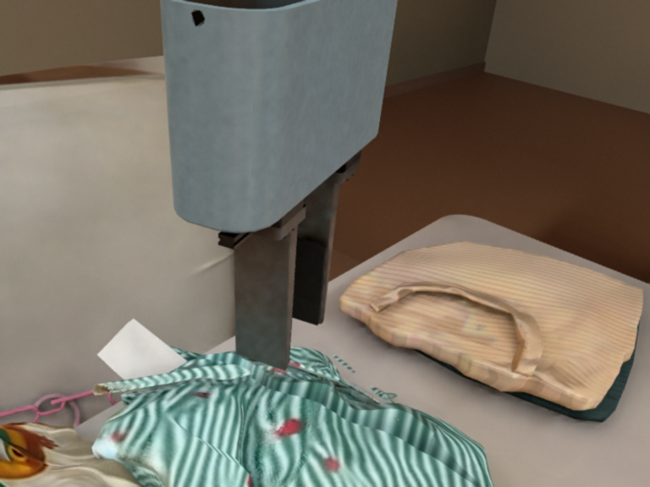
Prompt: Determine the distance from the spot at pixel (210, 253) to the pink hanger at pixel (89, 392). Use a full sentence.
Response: The 3D distance between the spot at pixel (210, 253) and the pink hanger at pixel (89, 392) comes to 19.5 centimetres.

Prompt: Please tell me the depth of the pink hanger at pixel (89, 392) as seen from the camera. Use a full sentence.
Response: Seen from the camera, the pink hanger at pixel (89, 392) lies at a depth of 65.9 centimetres.

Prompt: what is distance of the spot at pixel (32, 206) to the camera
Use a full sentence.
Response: From where the picture was taken, the spot at pixel (32, 206) is about 61.5 centimetres away.

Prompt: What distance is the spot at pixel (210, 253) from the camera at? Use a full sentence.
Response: The camera's distance to the spot at pixel (210, 253) comes out to 74.7 centimetres.

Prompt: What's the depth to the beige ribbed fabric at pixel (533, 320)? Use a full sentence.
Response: From the lens, the beige ribbed fabric at pixel (533, 320) is about 56.7 centimetres away.

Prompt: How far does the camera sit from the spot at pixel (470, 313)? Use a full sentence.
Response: The spot at pixel (470, 313) has a depth from the camera of 59.9 centimetres.

